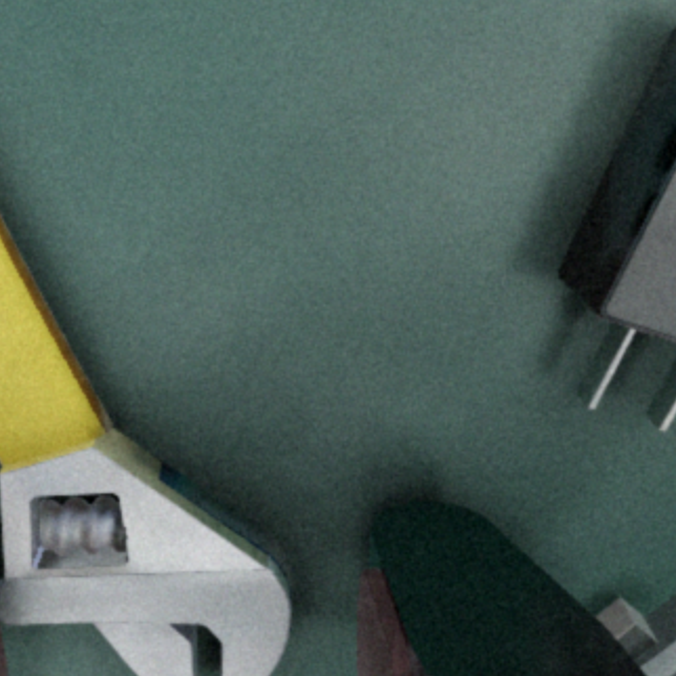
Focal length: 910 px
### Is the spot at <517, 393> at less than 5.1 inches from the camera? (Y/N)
N

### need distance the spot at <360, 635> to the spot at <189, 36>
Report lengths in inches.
3.9 inches

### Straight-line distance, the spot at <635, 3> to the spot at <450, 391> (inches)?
2.5 inches

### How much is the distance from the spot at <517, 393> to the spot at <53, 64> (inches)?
3.7 inches

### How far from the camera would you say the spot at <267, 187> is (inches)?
5.8 inches

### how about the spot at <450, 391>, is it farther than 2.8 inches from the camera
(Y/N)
Y

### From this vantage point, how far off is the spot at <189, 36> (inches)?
5.5 inches

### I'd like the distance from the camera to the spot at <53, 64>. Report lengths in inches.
5.5 inches

